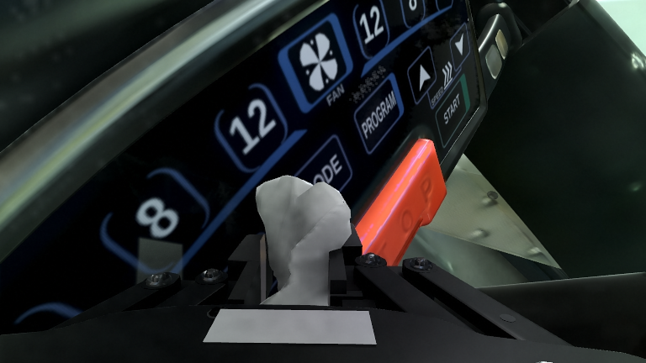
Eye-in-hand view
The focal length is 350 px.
- If I'm looking through this camera, how far away is the red emergency stop key at pixel column 374, row 229?
- Approximately 16.3 centimeters.
- Depth ordering question: the point at column 589, row 118 in front of the point at column 216, row 121 relative to the camera? Answer yes or no.
- No.
- Seen from the camera, which is farther off, the point at column 202, row 86 or the point at column 14, row 197?
- It would be the point at column 202, row 86.
- Need the farther of the point at column 88, row 313 and the point at column 251, row 96 from the camera.
- The point at column 251, row 96 is farther.
- i need the depth for the point at column 333, row 138
- Estimated at 14.6 centimeters.
